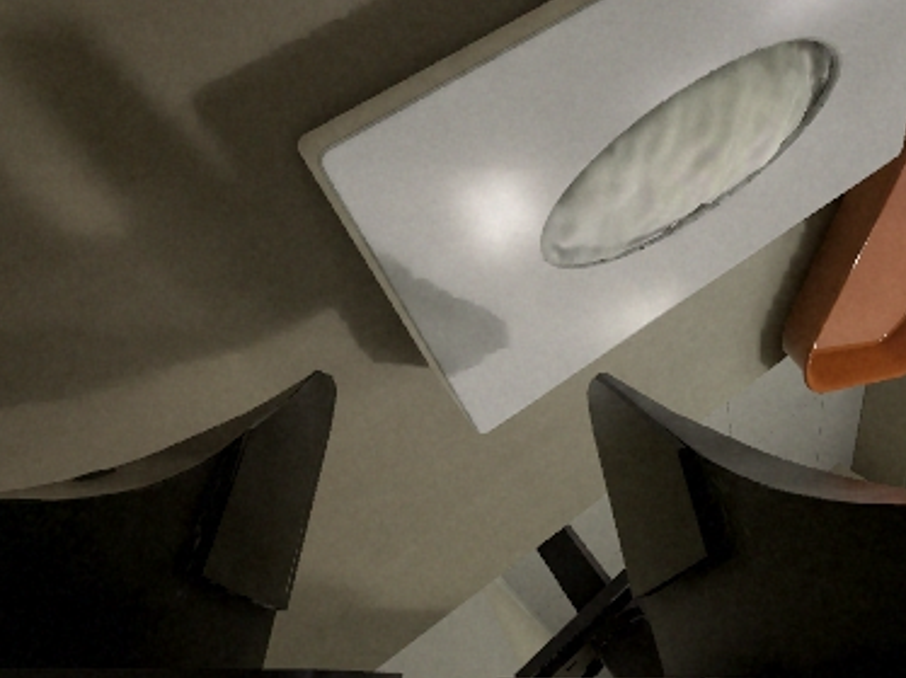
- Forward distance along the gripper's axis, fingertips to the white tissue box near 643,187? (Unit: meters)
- 0.065 meters
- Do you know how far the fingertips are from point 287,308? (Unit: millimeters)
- 94 millimeters
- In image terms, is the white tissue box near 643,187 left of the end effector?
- No
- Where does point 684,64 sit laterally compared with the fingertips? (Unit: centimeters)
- 7.6 centimeters right
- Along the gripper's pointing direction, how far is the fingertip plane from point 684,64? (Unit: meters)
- 0.085 meters
